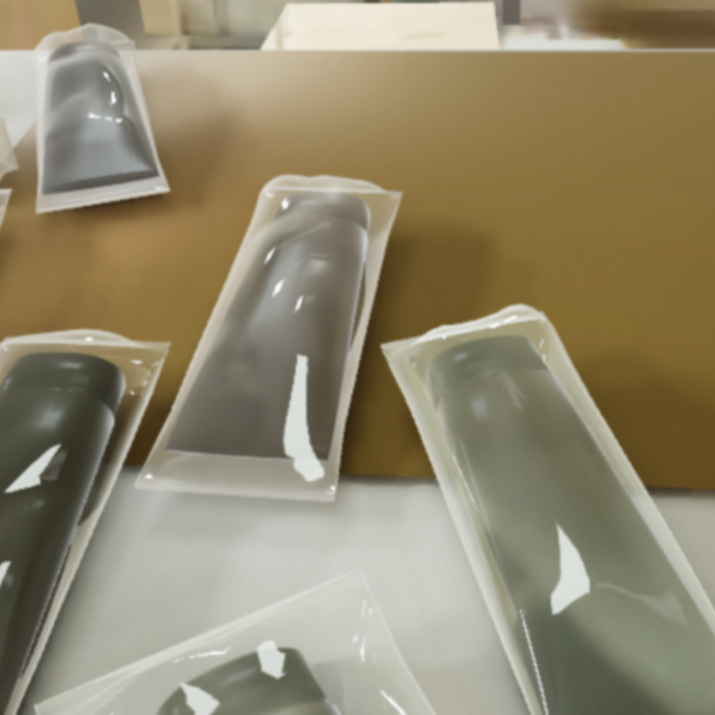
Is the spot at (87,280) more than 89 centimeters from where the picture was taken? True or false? false
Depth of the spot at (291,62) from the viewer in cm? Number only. 56.5
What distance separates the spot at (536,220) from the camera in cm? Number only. 42.1
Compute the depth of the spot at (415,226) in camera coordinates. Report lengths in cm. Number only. 42.2
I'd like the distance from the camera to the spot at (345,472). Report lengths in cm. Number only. 31.2
